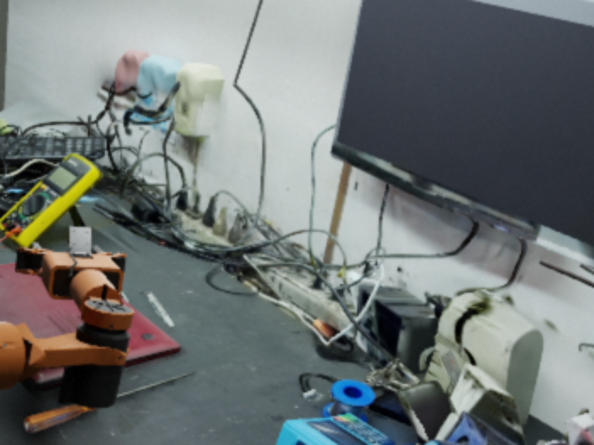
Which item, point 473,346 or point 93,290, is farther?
point 473,346

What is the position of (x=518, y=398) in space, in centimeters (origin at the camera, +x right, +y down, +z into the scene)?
(29.3, 23.3, 106.1)

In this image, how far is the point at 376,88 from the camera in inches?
45.65

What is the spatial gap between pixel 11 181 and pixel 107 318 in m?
0.969

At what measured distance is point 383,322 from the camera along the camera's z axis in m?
1.181

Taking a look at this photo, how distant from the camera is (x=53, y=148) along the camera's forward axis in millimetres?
1649

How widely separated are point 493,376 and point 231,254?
59.1 cm

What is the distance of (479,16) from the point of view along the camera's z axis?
1.026m

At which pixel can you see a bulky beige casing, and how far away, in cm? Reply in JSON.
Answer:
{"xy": [483, 334], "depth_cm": 103.5}

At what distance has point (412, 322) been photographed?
1.156 m

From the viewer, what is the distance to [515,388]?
1040 millimetres

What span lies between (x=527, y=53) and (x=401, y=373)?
492mm

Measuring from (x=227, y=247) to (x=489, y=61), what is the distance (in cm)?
61.7

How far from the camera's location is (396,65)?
112.8 centimetres

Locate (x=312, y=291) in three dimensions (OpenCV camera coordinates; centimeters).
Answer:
(2.5, 11.6, 132.3)

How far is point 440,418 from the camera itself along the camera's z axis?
3.430ft

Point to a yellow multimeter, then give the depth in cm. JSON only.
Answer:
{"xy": [61, 190], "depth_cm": 139.5}

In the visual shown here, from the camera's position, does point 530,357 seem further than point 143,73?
No
